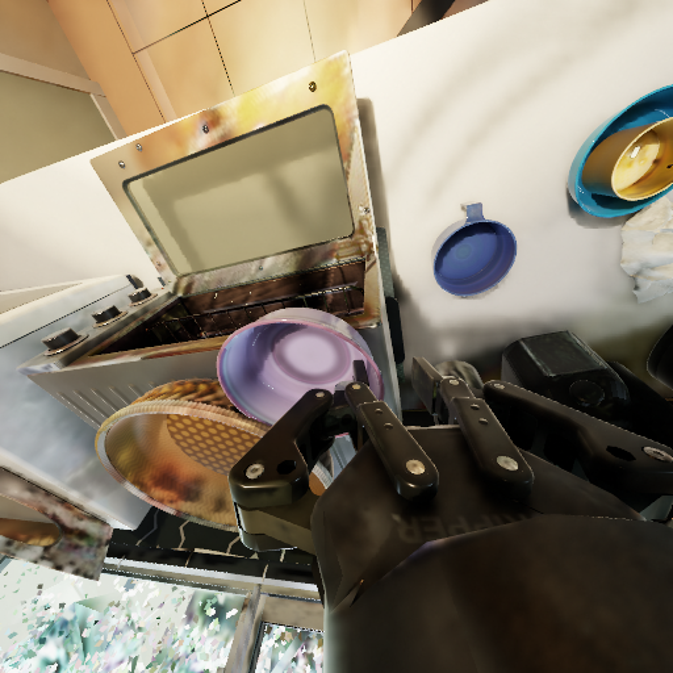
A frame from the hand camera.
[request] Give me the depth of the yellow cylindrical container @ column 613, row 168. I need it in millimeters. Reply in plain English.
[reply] The yellow cylindrical container @ column 613, row 168 lies at roughly 260 mm from the camera.
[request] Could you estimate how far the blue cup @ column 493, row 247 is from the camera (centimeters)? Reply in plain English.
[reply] The blue cup @ column 493, row 247 sits 36.8 cm from the camera.
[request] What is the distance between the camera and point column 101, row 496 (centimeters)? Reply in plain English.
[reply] Point column 101, row 496 lies at roughly 39.6 cm from the camera.
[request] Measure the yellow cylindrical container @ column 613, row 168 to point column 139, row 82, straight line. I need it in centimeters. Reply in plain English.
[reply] The actual distance between the yellow cylindrical container @ column 613, row 168 and point column 139, row 82 is close to 163.8 cm.
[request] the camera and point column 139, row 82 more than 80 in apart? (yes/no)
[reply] no
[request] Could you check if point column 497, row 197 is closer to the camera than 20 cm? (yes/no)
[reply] no
